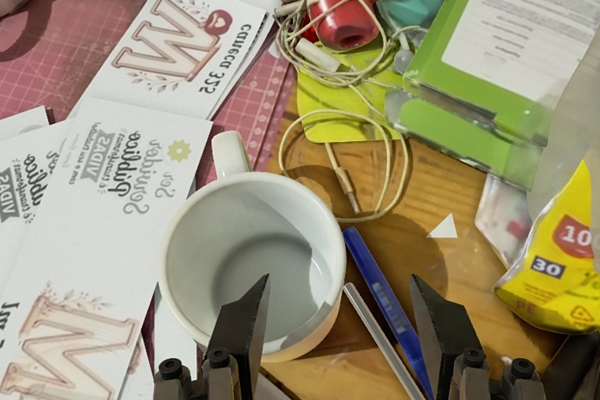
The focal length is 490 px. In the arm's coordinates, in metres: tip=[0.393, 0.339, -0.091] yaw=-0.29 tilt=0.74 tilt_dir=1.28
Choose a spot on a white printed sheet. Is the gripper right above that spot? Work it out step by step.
White printed sheet: pixel (25, 382)
Spot straight below the gripper: (339, 280)
Gap right in the picture ≈ -0.181 m
Gap up in the picture ≈ -0.041 m
Picture right, in the arm's axes = (cos(yaw), sin(yaw)) = (cos(-0.29), sin(-0.29)) = (0.958, -0.286)
Picture up, in the arm's axes = (-sin(yaw), cos(yaw)) = (0.286, 0.958)
Move = gap right × picture right + gap up × picture up = -0.181 × (0.958, -0.286) + (-0.041) × (0.286, 0.958) = (-0.185, 0.012) m
Goal = tip + move = (0.393, 0.339) + (-0.185, 0.012) = (0.208, 0.351) m
Distance to move = √((-0.185)² + 0.012²) = 0.185 m
Lined up (within 0.02 m)? 0.185 ≥ 0.02, so no
